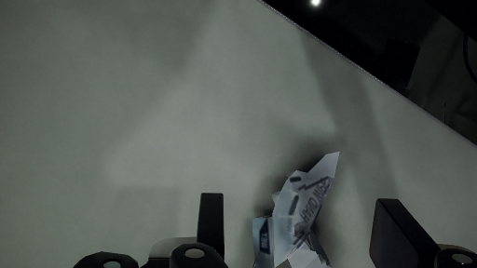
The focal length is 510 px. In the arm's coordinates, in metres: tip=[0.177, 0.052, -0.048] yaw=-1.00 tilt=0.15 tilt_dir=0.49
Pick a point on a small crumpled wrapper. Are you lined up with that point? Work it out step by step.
Small crumpled wrapper: at (282, 229)
Where the gripper would land: (287, 205)
Gap right in the picture ~ -0.001 m
Gap up in the picture ~ -0.010 m
Picture right, in the arm's axes = (cos(yaw), sin(yaw)) = (cos(-1.00), sin(-1.00)) = (0.540, -0.841)
Picture up, in the arm's axes = (-sin(yaw), cos(yaw)) = (0.841, 0.540)
Move = gap right * picture right + gap up * picture up = -0.001 * (0.540, -0.841) + (-0.010) * (0.841, 0.540) = (-0.009, -0.005) m
Goal = tip + move = (0.177, 0.052) + (-0.009, -0.005) = (0.168, 0.047) m
Length of the move = sqrt((-0.009)**2 + (-0.005)**2) = 0.010 m
Lined up (within 0.02 m)? 0.010 < 0.02, so yes
